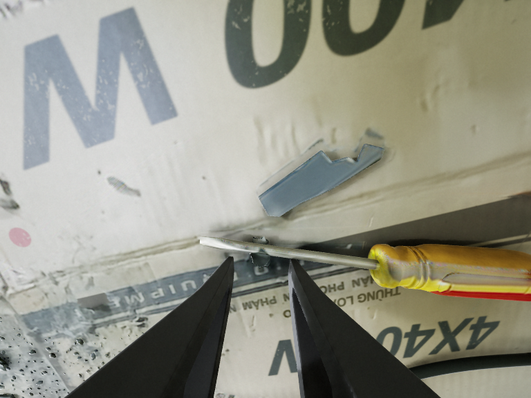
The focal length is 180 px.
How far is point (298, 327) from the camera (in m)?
0.083
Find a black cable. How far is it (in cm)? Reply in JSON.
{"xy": [519, 359], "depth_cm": 12.1}
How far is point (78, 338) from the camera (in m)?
0.126
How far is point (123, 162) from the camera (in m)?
0.097
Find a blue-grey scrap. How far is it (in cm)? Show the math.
Pixel: (312, 170)
Endpoints: (311, 157), (330, 189)
Span in pixels = √((330 - 311)² + (189 - 157)²) = 37 px
Physical span ≈ 2.1 cm
Distance from the camera = focal length · physical span / span in pixels = 180 · 2.1 / 37 = 10.2 cm
